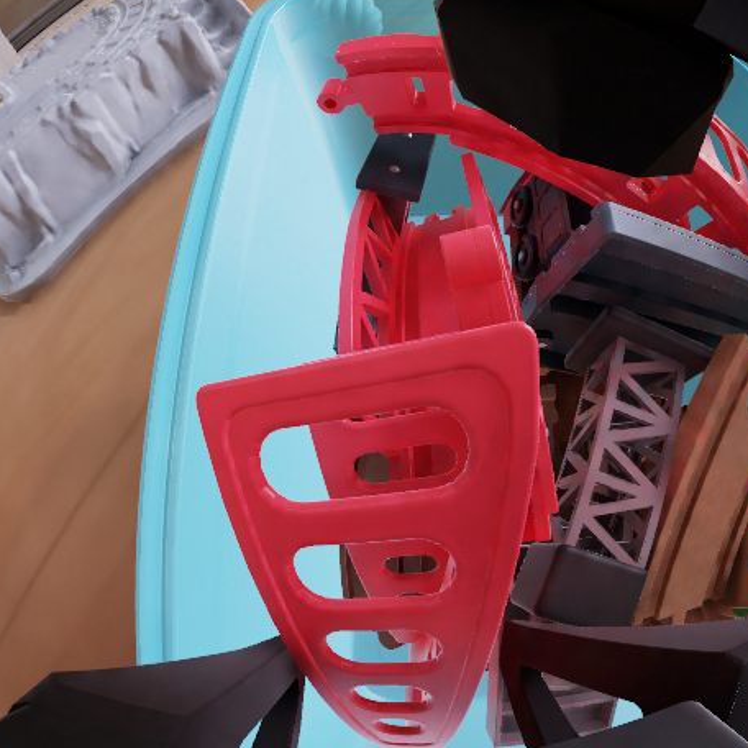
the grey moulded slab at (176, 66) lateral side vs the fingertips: Left
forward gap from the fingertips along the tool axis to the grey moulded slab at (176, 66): 138 mm
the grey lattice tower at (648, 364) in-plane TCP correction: Right 83 mm and up 74 mm
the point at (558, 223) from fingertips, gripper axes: Right 59 mm, up 124 mm and forward 33 mm
